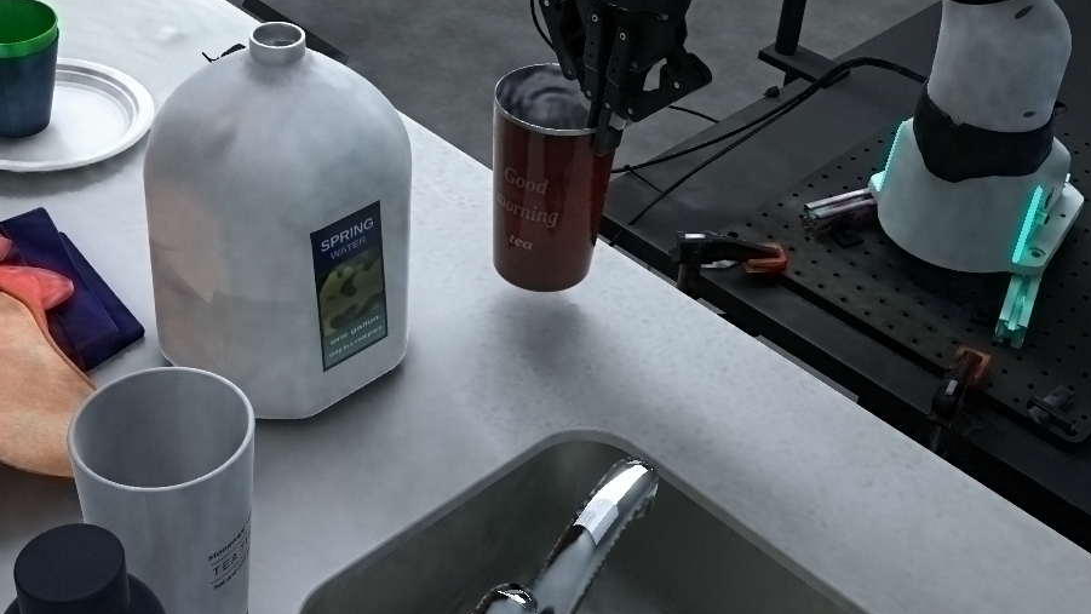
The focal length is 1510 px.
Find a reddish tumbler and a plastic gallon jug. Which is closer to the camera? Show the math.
Reddish tumbler: at (569, 204), depth ≈ 102.1 cm
Plastic gallon jug: at (254, 179), depth ≈ 88.7 cm
Compare the depths: 88.7 < 102.1
Answer: plastic gallon jug
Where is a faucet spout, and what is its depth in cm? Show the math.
Pixel: (579, 554)
Endpoints: (560, 536), (602, 565)
Size in the image = sqrt((602 - 560)^2 + (565 - 536)^2) = 51 px
Real size ≈ 2.6 cm
Distance from the camera = focal length * real size / size in the image = 1510 * 2.6 / 51 = 77.0 cm
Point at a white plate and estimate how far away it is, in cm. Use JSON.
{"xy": [119, 107], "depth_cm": 127.5}
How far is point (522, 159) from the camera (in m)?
1.002
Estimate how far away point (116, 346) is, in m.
1.024
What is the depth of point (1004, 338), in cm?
133.7
